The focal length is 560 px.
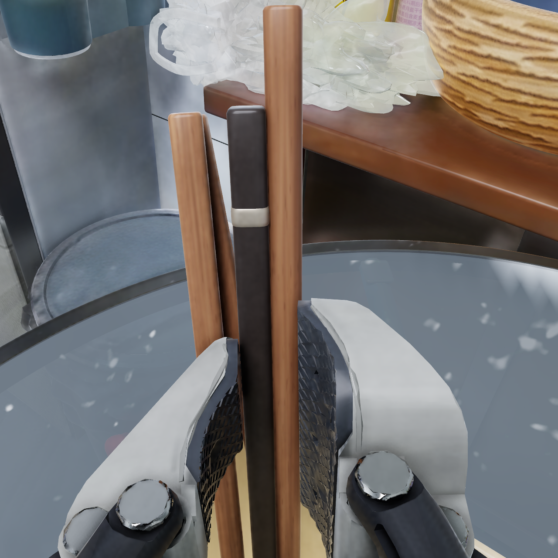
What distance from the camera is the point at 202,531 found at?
9.7 centimetres

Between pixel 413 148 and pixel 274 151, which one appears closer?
pixel 274 151

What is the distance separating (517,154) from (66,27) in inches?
20.15

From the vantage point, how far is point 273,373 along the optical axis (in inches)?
5.13

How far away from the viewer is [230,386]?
0.108 meters

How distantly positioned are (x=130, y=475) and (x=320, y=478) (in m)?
0.040

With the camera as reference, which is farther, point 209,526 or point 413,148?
point 413,148

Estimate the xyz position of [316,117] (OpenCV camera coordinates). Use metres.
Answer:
(0.044, -0.192, 0.666)

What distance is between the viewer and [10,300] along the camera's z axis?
2.915ft

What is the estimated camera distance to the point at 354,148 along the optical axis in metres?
0.636

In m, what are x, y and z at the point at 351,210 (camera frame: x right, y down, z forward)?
(0.098, -0.093, 0.764)

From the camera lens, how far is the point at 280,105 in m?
0.106

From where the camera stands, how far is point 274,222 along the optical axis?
11.5 cm

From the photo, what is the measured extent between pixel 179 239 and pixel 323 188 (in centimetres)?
25.2

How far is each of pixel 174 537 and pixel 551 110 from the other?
56.2cm

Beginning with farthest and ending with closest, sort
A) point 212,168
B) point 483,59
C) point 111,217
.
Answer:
point 111,217 > point 483,59 > point 212,168

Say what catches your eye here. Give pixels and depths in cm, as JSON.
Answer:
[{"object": "black chopstick", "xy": [251, 213], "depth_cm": 11.3}, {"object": "brown wooden chopstick", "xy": [288, 498], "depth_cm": 14.4}]

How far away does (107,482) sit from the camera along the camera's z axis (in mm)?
93
